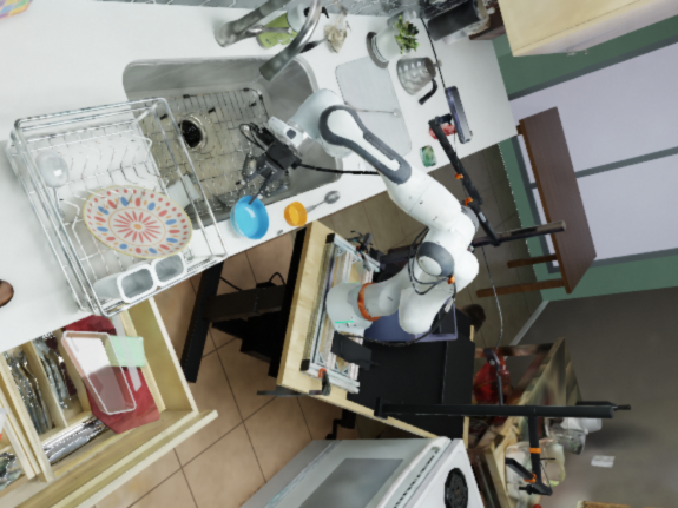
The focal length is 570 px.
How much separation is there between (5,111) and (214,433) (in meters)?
1.69

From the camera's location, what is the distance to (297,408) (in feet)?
9.25

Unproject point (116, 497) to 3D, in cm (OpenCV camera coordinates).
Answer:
(-80.1, 87.8, 205.7)

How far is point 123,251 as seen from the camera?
108.7cm

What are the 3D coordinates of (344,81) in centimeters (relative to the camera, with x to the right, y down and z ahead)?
(2.1, -59.9, 197.6)

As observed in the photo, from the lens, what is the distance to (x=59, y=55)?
1.19 metres

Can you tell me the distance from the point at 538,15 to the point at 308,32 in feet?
3.68

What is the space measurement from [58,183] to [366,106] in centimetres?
124.1

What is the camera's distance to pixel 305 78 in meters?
1.87

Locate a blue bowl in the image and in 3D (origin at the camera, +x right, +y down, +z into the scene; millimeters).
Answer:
[254,217], at (-228, -98, 1533)

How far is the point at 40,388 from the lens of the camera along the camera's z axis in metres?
1.24

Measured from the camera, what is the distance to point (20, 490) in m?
1.19

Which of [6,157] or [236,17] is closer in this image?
[6,157]

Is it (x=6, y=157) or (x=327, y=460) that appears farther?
(x=327, y=460)

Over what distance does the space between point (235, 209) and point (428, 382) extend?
1.36m

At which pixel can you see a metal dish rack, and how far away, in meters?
(17,145), 1.010 meters

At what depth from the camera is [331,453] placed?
2584 mm

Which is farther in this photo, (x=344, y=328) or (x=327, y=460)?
(x=327, y=460)

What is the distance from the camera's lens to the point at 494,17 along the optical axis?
2.81 meters
